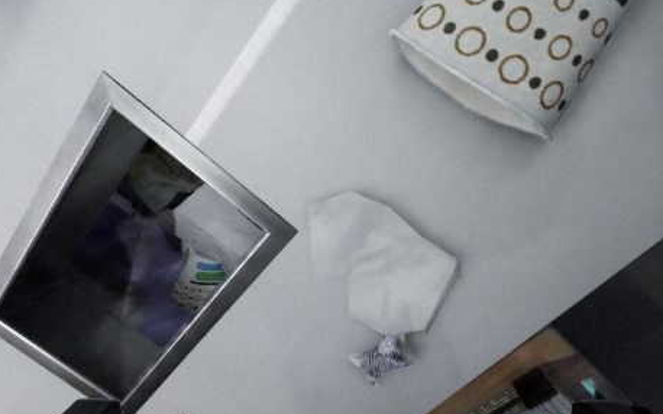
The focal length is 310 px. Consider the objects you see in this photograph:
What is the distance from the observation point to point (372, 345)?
277 mm

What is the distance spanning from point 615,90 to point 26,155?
0.435 metres

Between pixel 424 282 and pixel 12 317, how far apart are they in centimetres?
40.0

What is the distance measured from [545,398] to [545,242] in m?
0.235

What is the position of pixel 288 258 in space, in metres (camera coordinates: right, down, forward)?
(-0.036, 0.043, 0.257)

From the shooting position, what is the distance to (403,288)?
0.824 feet

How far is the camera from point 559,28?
0.155 metres

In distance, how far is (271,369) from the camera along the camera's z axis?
291mm

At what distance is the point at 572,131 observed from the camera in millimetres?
219

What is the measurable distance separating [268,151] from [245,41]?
0.076m

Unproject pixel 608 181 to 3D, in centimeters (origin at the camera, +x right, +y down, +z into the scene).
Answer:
(19.3, -1.8, 22.8)

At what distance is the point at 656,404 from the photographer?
1.312 meters

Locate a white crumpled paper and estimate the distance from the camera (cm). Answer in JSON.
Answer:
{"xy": [387, 265], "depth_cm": 24.7}

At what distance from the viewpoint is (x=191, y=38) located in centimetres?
21.2

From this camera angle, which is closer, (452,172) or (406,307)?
(452,172)

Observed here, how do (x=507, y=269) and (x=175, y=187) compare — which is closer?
(x=507, y=269)

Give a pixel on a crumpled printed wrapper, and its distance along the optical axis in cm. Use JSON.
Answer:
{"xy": [388, 358], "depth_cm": 26.6}

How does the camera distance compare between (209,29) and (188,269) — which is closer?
(209,29)

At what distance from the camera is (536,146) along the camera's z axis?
22.3 cm
